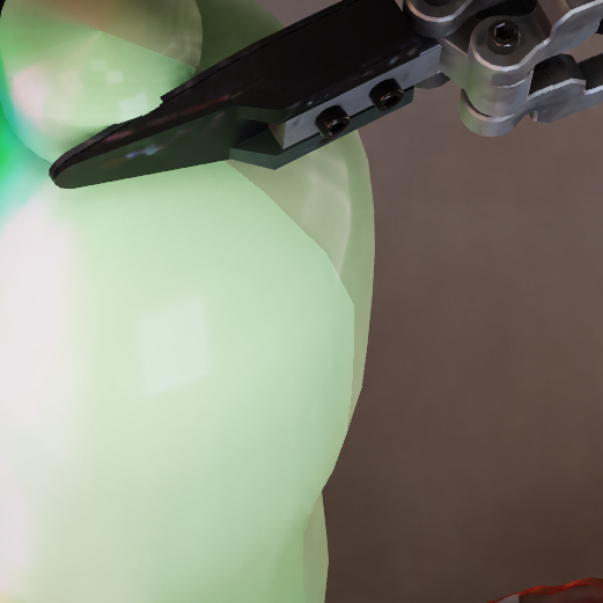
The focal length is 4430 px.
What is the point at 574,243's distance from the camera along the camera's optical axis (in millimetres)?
2019

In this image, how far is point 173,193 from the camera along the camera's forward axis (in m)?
0.711

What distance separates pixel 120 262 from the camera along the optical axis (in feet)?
2.331

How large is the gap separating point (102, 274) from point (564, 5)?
0.284 ft

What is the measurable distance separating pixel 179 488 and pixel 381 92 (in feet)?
0.275

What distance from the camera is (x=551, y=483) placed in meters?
1.959

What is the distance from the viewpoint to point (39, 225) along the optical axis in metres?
0.710

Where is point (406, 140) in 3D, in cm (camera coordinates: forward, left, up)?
(204.6, -4.9, 7.4)

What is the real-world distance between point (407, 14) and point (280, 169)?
0.040 meters

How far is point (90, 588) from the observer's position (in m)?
0.770

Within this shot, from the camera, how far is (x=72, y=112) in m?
0.689

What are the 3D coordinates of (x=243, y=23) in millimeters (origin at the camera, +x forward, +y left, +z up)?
(738, 10, 46)

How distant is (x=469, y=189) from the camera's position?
203.3 centimetres

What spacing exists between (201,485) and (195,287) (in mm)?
44

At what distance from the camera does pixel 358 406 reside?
6.490ft

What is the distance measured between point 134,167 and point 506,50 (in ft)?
0.201

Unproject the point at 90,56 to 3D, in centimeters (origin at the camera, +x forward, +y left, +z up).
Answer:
(69.4, 3.3, 3.8)

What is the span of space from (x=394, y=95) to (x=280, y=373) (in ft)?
0.188
